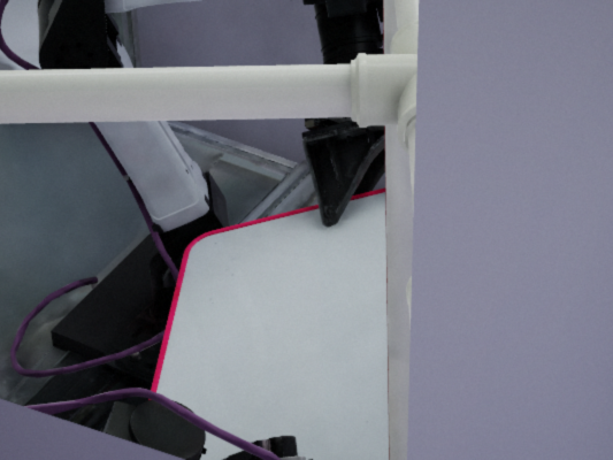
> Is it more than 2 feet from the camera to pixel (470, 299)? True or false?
True
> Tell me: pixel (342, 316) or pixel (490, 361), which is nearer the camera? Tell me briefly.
pixel (490, 361)
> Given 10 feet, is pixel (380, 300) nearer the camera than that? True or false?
True
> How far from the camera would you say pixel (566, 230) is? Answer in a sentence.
Its depth is about 2.8 feet.
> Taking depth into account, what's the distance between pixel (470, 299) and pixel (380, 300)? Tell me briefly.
About 3.6 feet.
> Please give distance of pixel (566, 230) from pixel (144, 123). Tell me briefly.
Somewhere around 4.0 feet.
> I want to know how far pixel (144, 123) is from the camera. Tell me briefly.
6.7 feet, roughly.
